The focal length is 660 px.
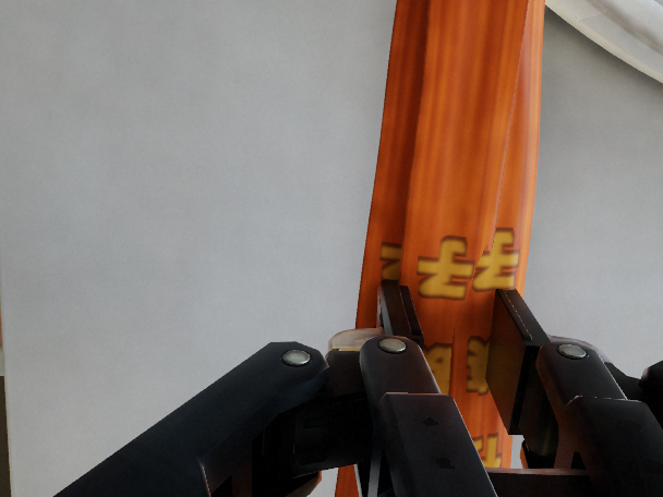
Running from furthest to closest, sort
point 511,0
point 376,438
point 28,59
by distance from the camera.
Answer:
point 28,59 → point 511,0 → point 376,438

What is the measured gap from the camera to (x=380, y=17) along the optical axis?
20.1 centimetres

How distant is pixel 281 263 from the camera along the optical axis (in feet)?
0.72

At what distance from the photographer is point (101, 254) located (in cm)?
22.0

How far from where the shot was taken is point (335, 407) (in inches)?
4.62

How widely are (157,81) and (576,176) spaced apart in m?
0.14

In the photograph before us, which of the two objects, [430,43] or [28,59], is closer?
[430,43]

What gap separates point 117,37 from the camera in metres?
0.20

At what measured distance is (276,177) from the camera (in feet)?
0.70

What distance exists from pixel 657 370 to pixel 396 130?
7.4 centimetres

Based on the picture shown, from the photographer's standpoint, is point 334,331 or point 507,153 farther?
point 334,331

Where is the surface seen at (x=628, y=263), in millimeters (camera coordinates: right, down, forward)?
(99, 5, 220)

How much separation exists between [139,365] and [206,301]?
0.03 metres

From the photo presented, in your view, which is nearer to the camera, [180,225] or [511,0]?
[511,0]

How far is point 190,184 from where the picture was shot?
8.44 inches

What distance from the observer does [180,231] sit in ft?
0.72

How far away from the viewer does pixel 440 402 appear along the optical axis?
0.329 feet

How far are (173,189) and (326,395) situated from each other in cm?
11.8

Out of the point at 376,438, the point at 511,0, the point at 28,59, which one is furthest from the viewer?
the point at 28,59

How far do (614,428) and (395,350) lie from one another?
4.0 centimetres

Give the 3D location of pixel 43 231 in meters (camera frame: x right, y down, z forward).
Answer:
(-0.095, -0.006, 0.219)

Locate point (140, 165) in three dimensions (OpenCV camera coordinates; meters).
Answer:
(-0.061, -0.027, 0.213)

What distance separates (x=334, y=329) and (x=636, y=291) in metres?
0.10
